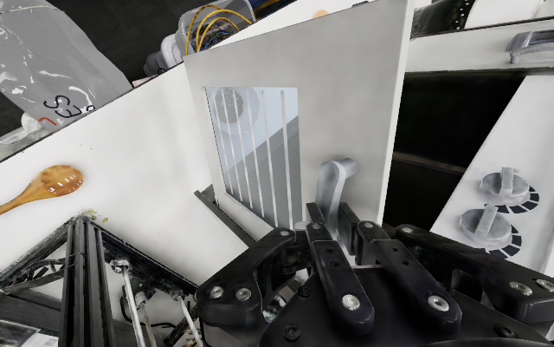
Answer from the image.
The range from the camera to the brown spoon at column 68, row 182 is 36 cm.
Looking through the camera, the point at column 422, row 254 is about 12 cm away.
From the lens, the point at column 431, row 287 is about 7 cm away.
